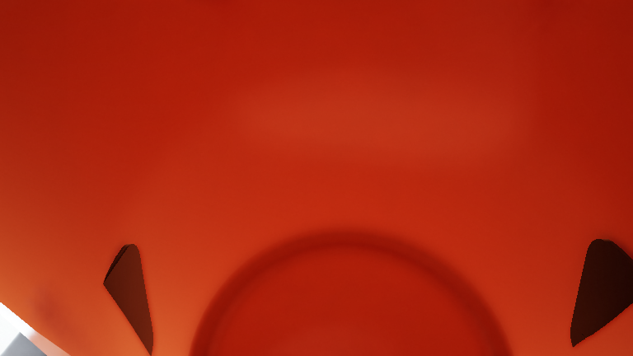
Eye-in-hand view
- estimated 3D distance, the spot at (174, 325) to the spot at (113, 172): 0.042 m
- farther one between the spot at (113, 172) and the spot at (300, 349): the spot at (300, 349)
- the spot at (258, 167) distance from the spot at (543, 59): 0.057 m
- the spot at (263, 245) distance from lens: 0.123 m
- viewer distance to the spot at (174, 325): 0.095 m
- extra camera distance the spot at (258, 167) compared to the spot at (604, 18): 0.038 m
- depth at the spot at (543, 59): 0.073 m
